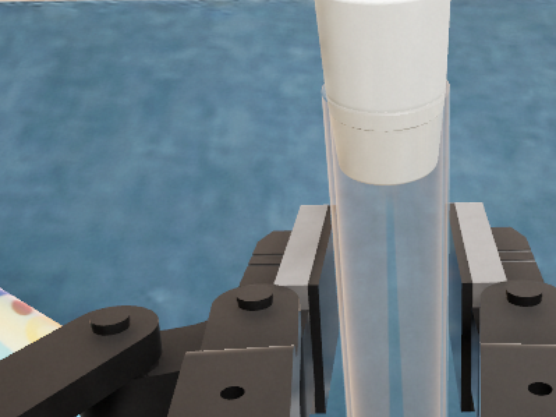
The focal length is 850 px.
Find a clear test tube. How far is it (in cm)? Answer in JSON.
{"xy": [411, 289], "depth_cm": 14.1}
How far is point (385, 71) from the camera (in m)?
0.12
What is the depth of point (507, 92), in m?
0.46
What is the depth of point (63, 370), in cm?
10.1
